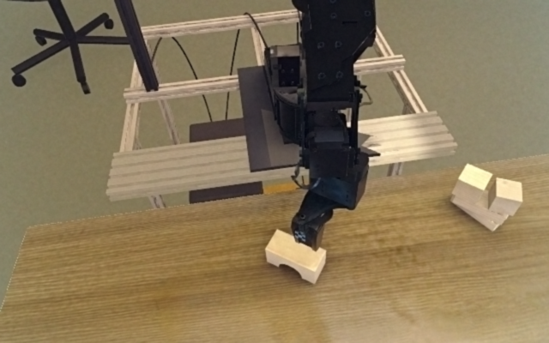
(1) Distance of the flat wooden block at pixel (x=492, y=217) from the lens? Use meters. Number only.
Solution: 0.481
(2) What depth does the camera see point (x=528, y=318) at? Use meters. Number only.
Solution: 0.423
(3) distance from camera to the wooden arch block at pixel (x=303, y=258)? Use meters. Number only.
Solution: 0.448
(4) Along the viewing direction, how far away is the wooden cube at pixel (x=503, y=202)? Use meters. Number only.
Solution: 0.459
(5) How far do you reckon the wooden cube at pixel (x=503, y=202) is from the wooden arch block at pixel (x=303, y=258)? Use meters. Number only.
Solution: 0.236
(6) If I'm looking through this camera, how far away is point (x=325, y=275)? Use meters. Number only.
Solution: 0.466
